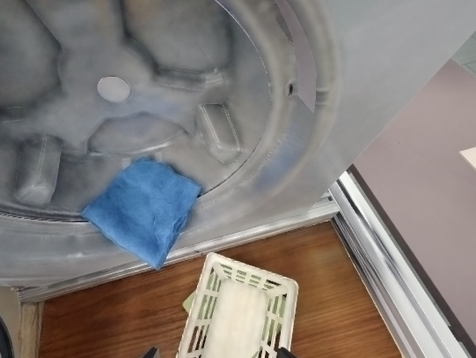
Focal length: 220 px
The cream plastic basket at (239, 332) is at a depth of 273 mm.
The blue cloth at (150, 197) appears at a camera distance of 255 mm.
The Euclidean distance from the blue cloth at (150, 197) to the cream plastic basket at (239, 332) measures 199 mm.
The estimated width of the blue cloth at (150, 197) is 100 mm.
